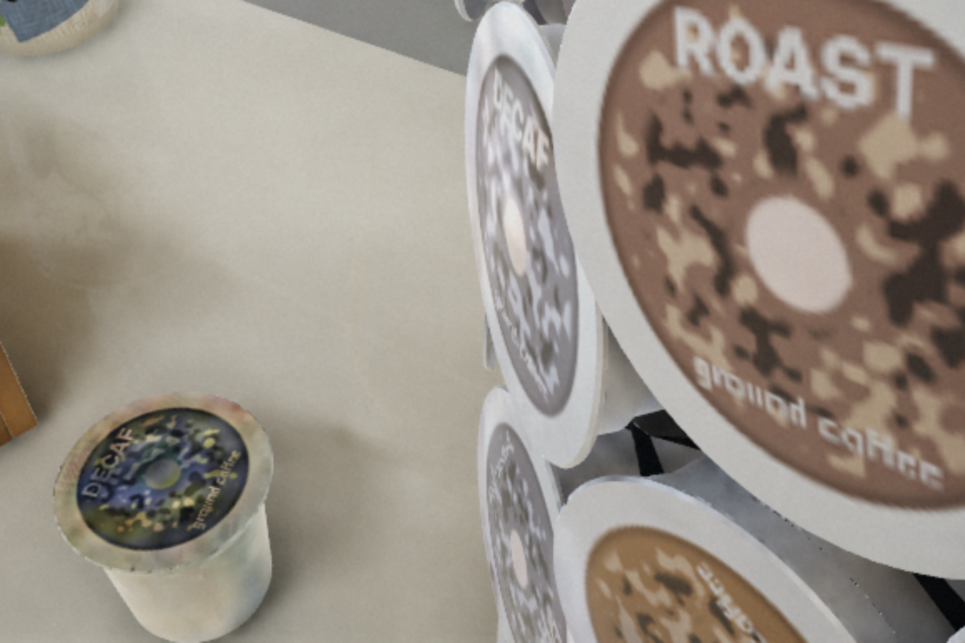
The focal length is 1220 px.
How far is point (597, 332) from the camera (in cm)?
11.2
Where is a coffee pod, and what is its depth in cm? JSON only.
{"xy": [154, 530], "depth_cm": 27.1}
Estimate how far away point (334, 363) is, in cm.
36.3
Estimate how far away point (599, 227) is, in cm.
10.2
